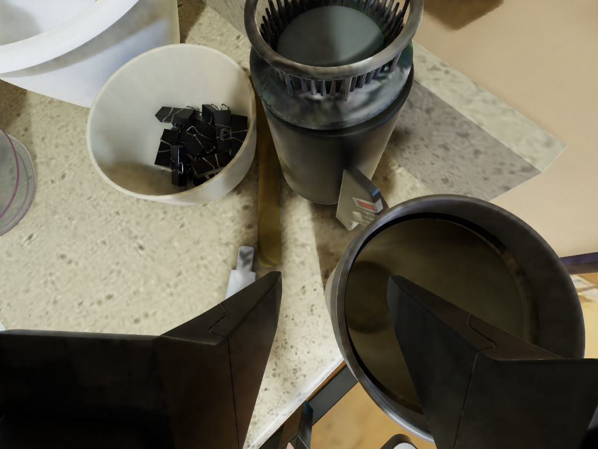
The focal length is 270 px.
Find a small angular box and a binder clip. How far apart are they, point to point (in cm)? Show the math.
Small angular box: pixel (358, 200), depth ≈ 20.1 cm
Binder clip: pixel (199, 140), depth ≈ 30.1 cm
Difference in the image plane ≈ 17.0 cm
Depth difference = 30.1 - 20.1 = 10.0 cm
Straight-line distance = √(difference in the image plane² + depth difference²) = √(17.0² + 10.0²) = 19.7 cm
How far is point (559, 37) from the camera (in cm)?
14.9
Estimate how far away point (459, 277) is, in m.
0.151
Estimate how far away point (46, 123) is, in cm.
35.3
